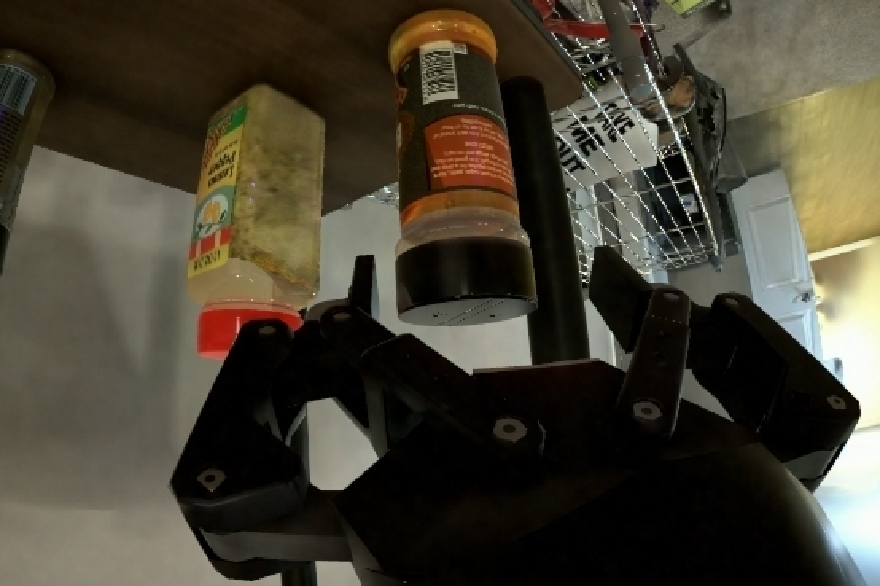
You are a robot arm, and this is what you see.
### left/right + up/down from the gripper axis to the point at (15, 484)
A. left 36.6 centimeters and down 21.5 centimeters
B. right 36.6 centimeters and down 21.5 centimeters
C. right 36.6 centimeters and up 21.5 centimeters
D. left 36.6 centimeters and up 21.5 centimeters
A. left 36.6 centimeters and down 21.5 centimeters

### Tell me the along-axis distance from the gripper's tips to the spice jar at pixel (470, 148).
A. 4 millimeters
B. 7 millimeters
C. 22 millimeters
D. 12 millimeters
C. 22 millimeters

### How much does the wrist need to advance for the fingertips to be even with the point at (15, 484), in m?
0.019 meters.

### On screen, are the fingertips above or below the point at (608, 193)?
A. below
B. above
A. below

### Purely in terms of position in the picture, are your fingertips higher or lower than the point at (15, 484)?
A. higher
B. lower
A. higher

